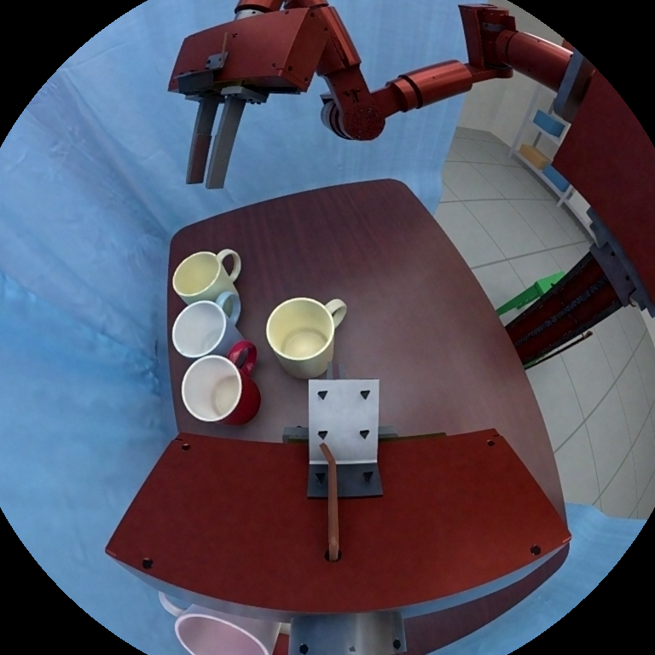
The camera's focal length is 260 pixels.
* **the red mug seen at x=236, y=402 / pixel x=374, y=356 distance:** 216 mm
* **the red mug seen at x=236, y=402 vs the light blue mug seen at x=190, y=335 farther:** the light blue mug
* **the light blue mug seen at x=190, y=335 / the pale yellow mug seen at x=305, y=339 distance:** 176 mm
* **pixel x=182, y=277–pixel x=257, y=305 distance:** 135 mm
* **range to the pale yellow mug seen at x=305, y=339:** 393 mm
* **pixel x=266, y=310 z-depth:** 423 mm
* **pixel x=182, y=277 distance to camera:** 361 mm
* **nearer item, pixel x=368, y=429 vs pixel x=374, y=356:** pixel x=368, y=429
